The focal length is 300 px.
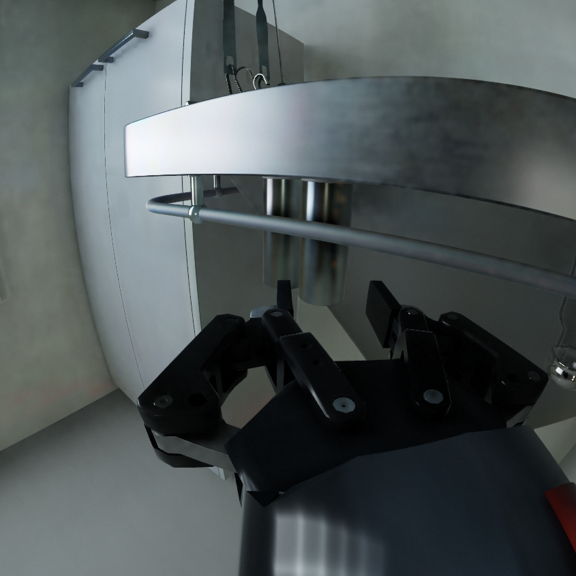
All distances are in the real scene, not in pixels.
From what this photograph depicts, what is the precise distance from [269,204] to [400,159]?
0.338 feet

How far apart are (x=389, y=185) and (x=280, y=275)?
111 mm

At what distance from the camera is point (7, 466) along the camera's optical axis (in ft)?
1.858

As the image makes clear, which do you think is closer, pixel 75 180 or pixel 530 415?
pixel 530 415

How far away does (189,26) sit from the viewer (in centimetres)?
30.5

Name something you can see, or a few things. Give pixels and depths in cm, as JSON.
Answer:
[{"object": "cabinet door", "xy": [96, 220], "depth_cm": 64.7}]

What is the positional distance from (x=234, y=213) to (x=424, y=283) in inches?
6.79

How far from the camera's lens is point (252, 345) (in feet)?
0.385

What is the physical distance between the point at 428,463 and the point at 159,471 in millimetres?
980

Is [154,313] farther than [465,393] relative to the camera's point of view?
Yes

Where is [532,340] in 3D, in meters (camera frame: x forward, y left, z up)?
(0.218, -0.232, -0.053)

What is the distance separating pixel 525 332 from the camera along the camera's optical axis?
0.711 ft

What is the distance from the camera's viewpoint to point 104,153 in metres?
0.534

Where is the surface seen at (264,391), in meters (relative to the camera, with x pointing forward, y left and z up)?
(0.760, 0.059, -0.274)

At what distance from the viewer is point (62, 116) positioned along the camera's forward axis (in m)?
0.617

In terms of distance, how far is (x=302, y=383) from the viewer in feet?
0.270

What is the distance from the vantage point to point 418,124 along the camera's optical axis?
100 mm

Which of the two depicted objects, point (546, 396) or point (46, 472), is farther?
point (46, 472)
